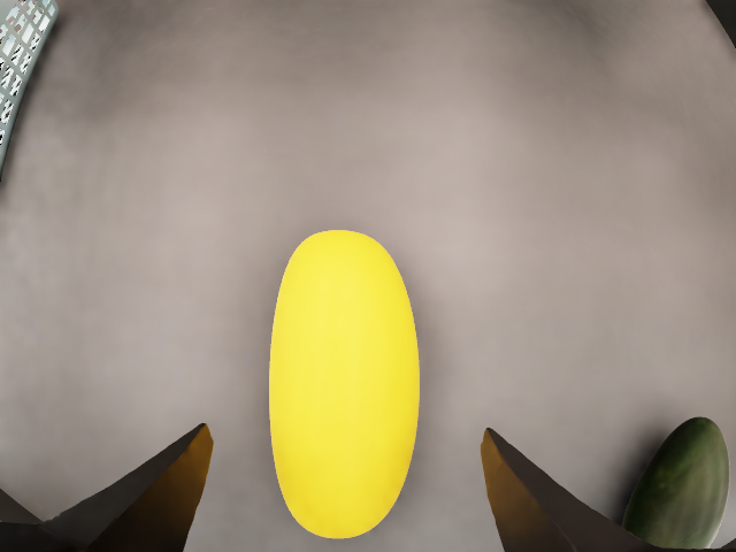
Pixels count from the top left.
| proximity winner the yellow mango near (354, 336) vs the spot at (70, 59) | the yellow mango near (354, 336) |
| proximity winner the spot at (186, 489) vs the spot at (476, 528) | the spot at (186, 489) |
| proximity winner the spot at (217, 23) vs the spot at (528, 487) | the spot at (528, 487) |
